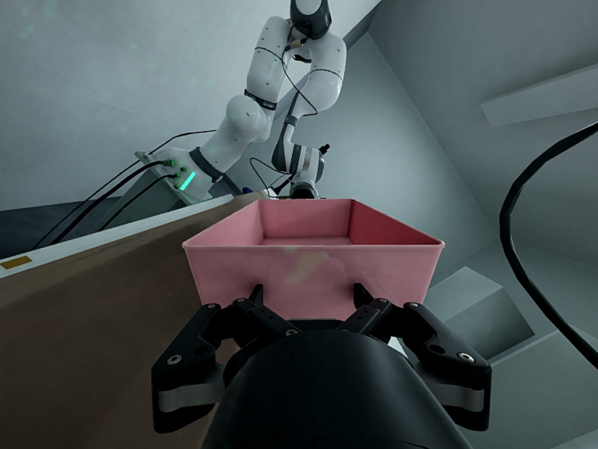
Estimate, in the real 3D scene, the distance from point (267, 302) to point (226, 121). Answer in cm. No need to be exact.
Roughly 58 cm in a straight line.

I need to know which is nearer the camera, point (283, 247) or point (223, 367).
That's point (223, 367).

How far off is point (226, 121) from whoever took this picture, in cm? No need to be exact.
58 cm or so.

